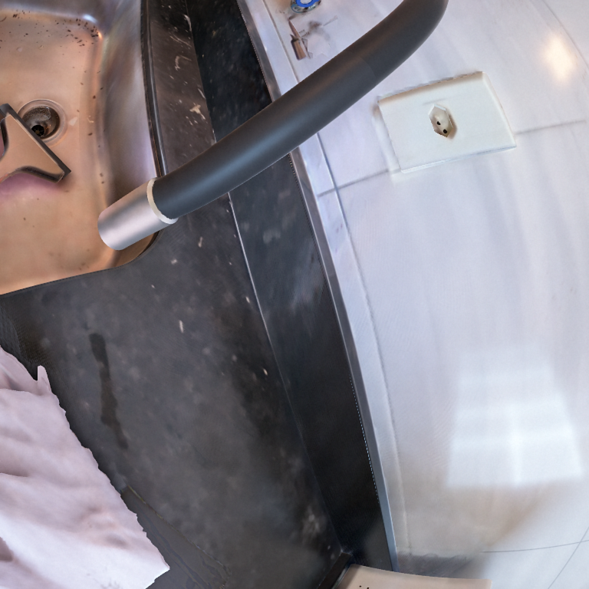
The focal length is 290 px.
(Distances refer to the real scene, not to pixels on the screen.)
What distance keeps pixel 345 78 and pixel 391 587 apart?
0.608 metres

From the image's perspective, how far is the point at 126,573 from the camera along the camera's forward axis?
0.376ft

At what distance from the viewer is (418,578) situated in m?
0.277

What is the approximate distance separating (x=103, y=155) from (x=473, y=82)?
49.1 cm

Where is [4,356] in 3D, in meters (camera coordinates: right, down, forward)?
(-0.200, 0.043, 0.124)

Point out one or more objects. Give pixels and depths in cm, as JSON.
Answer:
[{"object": "black tap spout", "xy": [370, 50], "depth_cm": 7.8}, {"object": "squeegee", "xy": [14, 136], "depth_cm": 21.3}, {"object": "cream wall socket", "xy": [415, 133], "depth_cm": 22.6}]

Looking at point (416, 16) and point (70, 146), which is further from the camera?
point (70, 146)

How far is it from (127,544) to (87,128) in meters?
0.541

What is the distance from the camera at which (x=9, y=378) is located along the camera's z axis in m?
0.122

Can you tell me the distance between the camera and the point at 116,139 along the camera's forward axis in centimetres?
32.2

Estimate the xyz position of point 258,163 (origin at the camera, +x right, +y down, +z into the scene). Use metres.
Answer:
(-0.013, -0.048, 0.099)

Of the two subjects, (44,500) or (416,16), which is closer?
(416,16)

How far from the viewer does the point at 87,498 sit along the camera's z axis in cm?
12.6

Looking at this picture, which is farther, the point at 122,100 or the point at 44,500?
the point at 122,100

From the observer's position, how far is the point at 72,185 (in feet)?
1.024

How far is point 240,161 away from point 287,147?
0.72 inches

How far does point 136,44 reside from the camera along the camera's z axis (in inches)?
10.42

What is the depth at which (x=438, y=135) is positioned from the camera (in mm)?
216
